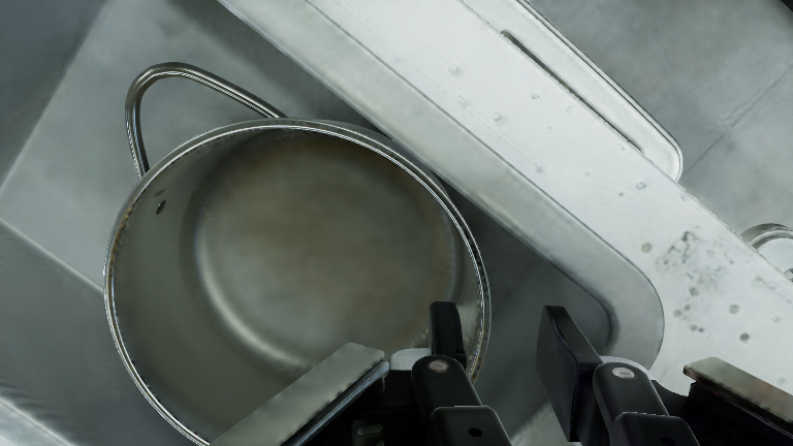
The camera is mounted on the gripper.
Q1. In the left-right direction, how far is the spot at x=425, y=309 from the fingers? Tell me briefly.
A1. Probably 0.018 m left.

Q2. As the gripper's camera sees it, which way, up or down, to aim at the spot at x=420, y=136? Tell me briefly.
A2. Up from the camera's view.

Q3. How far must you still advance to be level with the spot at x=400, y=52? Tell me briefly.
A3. About 0.011 m.

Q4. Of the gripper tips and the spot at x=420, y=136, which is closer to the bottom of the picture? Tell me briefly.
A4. The gripper tips are closer to the bottom edge than the spot at x=420, y=136.

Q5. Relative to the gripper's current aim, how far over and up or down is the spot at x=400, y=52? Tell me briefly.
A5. The move is 0.029 m left and 0.081 m up.

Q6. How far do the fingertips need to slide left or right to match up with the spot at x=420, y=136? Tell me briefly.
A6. Best guess: 0.023 m left.

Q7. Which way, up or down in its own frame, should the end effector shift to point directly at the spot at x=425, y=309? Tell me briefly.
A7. Move the gripper down.

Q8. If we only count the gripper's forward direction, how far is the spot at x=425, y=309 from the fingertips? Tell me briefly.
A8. I'd say 0.072 m.

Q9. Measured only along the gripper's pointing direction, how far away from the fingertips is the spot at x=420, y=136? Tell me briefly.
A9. 0.007 m in the pointing direction.

